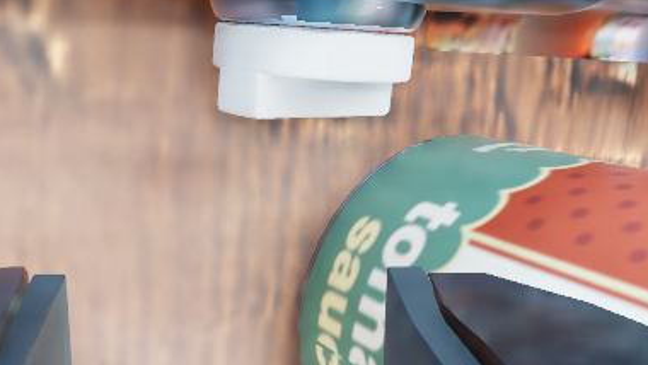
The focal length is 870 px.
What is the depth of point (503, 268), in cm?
11.8
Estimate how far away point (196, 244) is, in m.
0.141
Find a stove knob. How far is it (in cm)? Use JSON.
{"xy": [258, 62], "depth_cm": 11.2}
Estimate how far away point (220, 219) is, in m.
0.142
